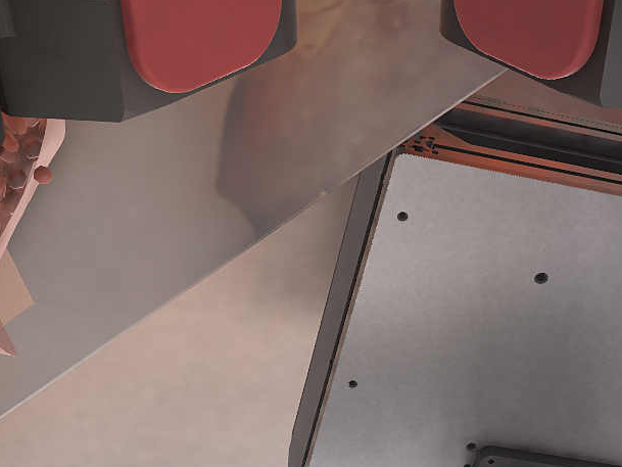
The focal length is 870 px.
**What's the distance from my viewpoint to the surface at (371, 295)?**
~81.6 centimetres

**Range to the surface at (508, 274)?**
~80.1 centimetres

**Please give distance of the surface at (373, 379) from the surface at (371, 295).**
~10.2 centimetres

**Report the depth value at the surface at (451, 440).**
~90.8 centimetres

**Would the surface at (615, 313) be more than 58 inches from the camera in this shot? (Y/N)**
N

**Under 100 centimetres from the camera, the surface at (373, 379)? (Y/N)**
Y

